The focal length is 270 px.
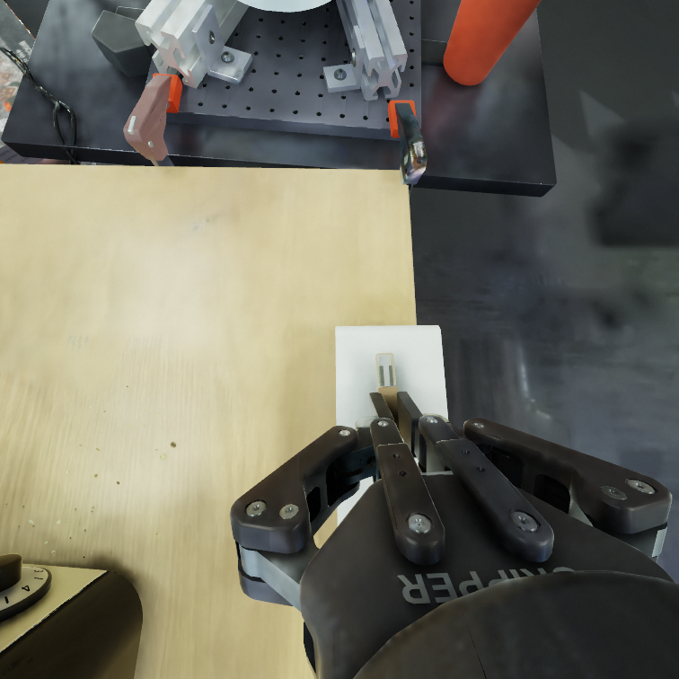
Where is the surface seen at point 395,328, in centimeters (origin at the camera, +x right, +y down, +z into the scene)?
(4.0, -0.8, 19.3)

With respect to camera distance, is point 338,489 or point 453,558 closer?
point 453,558

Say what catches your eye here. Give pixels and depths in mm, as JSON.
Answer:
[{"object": "red cup", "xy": [469, 37], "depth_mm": 282}, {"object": "black cord", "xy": [38, 87], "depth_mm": 288}]

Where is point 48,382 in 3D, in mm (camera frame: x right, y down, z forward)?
(-253, 37, 233)

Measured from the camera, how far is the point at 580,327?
3.428 feet

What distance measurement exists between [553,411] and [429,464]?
115.8 centimetres

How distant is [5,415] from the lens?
0.226 meters

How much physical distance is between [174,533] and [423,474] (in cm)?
22.8

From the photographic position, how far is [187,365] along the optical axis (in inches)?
9.40

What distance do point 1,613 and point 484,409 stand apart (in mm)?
1094

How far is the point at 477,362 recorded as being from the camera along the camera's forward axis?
1.006m

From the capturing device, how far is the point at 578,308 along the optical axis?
1060mm

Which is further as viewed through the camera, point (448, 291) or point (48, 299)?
point (448, 291)

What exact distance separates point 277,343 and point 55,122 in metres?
0.333

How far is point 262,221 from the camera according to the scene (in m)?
0.268

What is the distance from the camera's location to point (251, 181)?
0.276m

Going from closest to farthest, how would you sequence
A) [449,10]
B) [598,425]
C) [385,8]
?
[385,8] → [449,10] → [598,425]

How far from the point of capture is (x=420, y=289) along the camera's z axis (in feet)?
3.461
